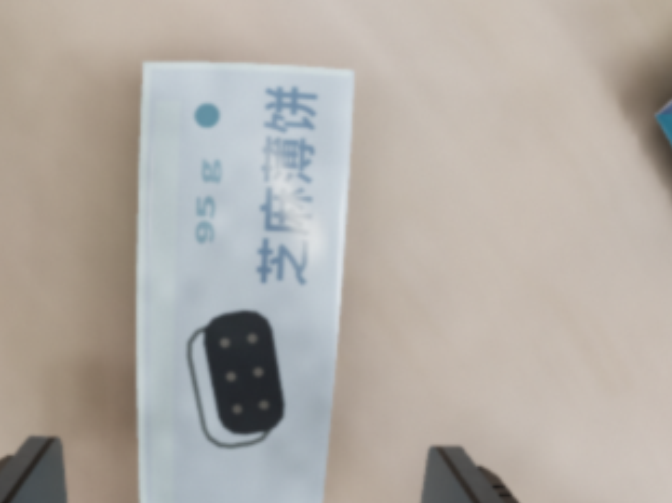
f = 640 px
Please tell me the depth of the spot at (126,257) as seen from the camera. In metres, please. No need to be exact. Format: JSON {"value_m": 0.18}
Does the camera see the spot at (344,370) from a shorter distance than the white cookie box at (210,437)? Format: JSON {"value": false}
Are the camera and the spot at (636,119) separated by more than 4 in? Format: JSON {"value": true}
